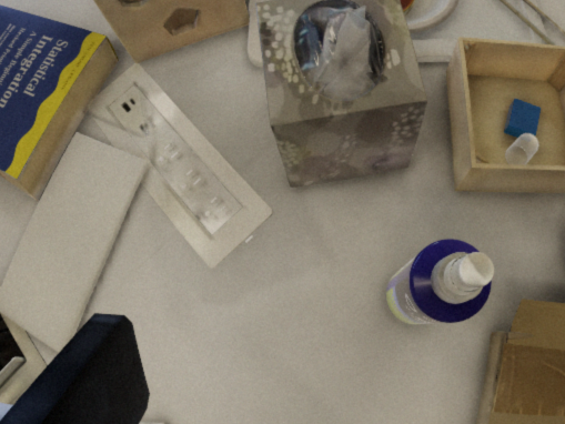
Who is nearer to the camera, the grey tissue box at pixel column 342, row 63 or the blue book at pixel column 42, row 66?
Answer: The grey tissue box.
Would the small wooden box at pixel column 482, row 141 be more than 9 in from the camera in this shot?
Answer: Yes.
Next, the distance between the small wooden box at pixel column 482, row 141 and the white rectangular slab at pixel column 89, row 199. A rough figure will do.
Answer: 15 in.
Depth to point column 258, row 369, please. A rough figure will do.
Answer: 15 in.
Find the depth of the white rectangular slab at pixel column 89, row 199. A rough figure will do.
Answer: 17 in.
